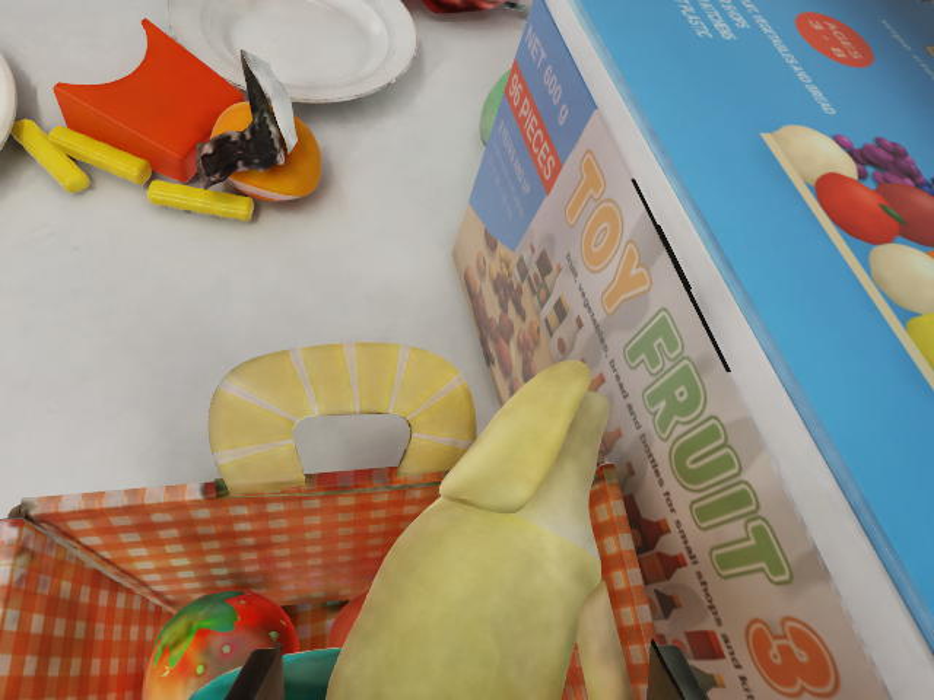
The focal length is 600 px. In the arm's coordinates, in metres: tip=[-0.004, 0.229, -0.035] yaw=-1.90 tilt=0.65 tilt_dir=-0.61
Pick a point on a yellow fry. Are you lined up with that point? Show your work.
Yellow fry: pixel (88, 150)
Going straight down, the gripper lands at: (450, 652)
Gap right in the image ≈ -0.184 m
Gap up in the image ≈ 0.239 m
Image right, in the arm's axes = (cos(yaw), sin(yaw)) = (cos(-1.90), sin(-1.90)) = (-0.323, -0.946)
Image up, in the arm's axes = (-sin(yaw), cos(yaw)) = (0.946, -0.323)
Move = gap right × image right + gap up × image up = -0.184 × (-0.323, -0.946) + 0.239 × (0.946, -0.323) = (0.286, 0.097) m
Target = tip + move = (-0.004, 0.229) + (0.286, 0.097) = (0.282, 0.326) m
Distance to move = √(0.286² + 0.097²) = 0.302 m
Lined up (within 0.02 m)? 0.302 ≥ 0.02, so no
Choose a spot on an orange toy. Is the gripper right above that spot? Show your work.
Orange toy: pixel (263, 133)
Going straight down, the gripper lands at: (450, 652)
Gap right in the image ≈ -0.091 m
Gap up in the image ≈ 0.235 m
Image right, in the arm's axes = (cos(yaw), sin(yaw)) = (cos(-1.90), sin(-1.90)) = (-0.323, -0.946)
Image up, in the arm's axes = (-sin(yaw), cos(yaw)) = (0.946, -0.323)
Move = gap right × image right + gap up × image up = -0.091 × (-0.323, -0.946) + 0.235 × (0.946, -0.323) = (0.252, 0.010) m
Target = tip + move = (-0.004, 0.229) + (0.252, 0.010) = (0.248, 0.239) m
Distance to move = √(0.252² + 0.010²) = 0.252 m
Lined up (within 0.02 m)? 0.252 ≥ 0.02, so no
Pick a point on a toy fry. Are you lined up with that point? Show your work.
Toy fry: pixel (67, 168)
Going straight down, the gripper lands at: (450, 652)
Gap right in the image ≈ -0.191 m
Gap up in the image ≈ 0.226 m
Image right, in the arm's axes = (cos(yaw), sin(yaw)) = (cos(-1.90), sin(-1.90)) = (-0.323, -0.946)
Image up, in the arm's axes = (-sin(yaw), cos(yaw)) = (0.946, -0.323)
Move = gap right × image right + gap up × image up = -0.191 × (-0.323, -0.946) + 0.226 × (0.946, -0.323) = (0.275, 0.108) m
Target = tip + move = (-0.004, 0.229) + (0.275, 0.108) = (0.271, 0.337) m
Distance to move = √(0.275² + 0.108²) = 0.295 m
Lined up (within 0.02 m)? 0.295 ≥ 0.02, so no
